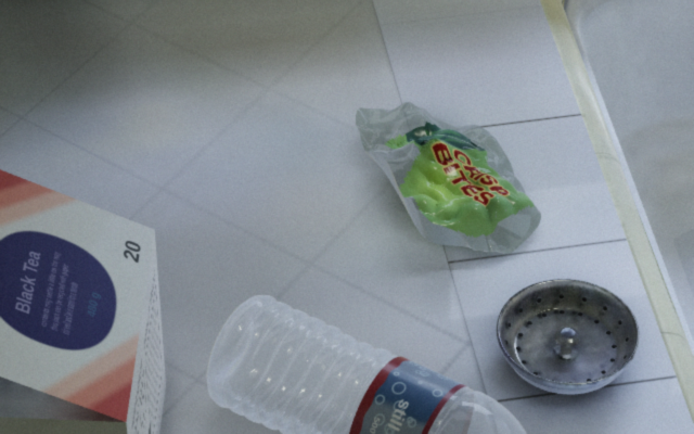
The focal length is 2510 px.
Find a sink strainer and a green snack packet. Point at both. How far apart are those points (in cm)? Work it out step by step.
Sink strainer: pixel (548, 314), depth ≈ 143.6 cm
Green snack packet: pixel (432, 178), depth ≈ 149.0 cm
Gap in the image plane ≈ 10.1 cm
Depth gap = 149.0 - 143.6 = 5.4 cm
Total distance = √(gap in the image plane² + depth gap²) = √(10.1² + 5.4²) = 11.5 cm
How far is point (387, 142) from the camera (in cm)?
152.8
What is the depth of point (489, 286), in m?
1.47
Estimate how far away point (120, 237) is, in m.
1.31
